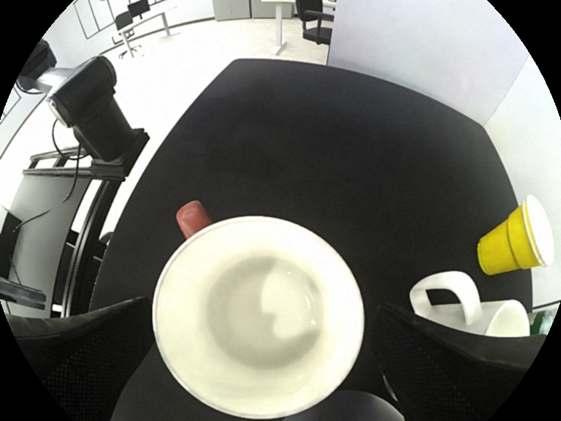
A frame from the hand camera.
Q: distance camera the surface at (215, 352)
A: 10.4 cm
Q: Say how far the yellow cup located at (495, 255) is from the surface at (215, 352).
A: 27.5 cm
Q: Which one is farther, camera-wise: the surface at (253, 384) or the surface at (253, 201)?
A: the surface at (253, 201)
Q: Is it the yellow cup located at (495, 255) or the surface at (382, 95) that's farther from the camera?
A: the surface at (382, 95)
